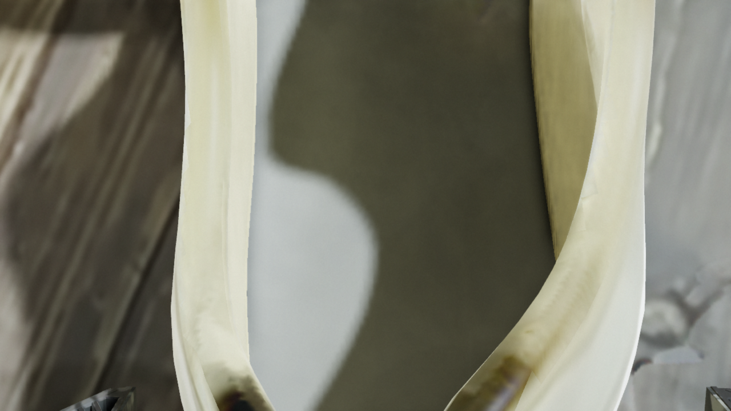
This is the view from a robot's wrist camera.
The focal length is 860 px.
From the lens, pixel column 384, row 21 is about 216 millimeters away.
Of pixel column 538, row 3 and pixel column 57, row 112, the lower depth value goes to pixel column 538, row 3.
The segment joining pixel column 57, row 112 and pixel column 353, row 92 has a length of 89 millimeters.
